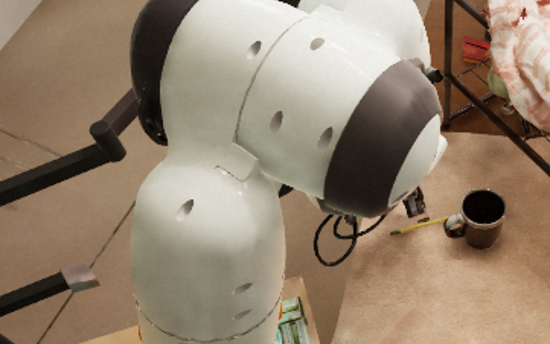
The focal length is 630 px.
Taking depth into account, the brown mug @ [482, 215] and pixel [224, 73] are 77.1 cm apart.
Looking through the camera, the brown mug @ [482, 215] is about 104.9 cm away.
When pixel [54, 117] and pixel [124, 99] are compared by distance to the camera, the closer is pixel [124, 99].
